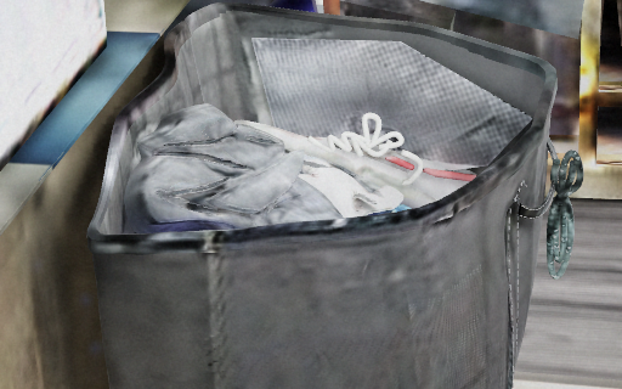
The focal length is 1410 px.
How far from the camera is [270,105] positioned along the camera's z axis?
4.047ft

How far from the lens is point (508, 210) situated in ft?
3.181

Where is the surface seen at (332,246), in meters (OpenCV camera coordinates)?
(0.013, 0.032, 0.877)

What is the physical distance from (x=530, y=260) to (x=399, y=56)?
216mm

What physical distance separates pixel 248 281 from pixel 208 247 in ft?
0.115

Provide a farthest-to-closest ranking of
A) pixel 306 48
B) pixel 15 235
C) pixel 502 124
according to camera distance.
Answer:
pixel 306 48 > pixel 502 124 > pixel 15 235

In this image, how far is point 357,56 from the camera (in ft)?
3.858

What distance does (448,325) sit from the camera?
0.921 meters

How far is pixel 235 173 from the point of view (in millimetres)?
1002

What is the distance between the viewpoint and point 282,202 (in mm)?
1000

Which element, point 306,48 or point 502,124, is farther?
point 306,48

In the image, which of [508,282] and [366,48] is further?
[366,48]

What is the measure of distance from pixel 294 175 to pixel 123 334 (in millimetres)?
167

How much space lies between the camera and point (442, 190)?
115.2 cm

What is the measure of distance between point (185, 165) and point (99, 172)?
0.076 meters

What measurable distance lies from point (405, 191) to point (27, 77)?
34.8 centimetres

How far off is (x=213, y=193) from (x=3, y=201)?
0.163 meters

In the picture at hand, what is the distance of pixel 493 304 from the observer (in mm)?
964

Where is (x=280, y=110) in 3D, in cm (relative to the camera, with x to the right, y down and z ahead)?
(-2.7, -7.4, 123.0)

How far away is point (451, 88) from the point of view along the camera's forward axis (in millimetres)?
1138

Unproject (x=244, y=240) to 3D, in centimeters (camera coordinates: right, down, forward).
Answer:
(-4.1, 2.8, 87.1)

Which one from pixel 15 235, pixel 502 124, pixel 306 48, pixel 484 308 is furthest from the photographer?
pixel 306 48

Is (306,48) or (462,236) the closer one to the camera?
(462,236)
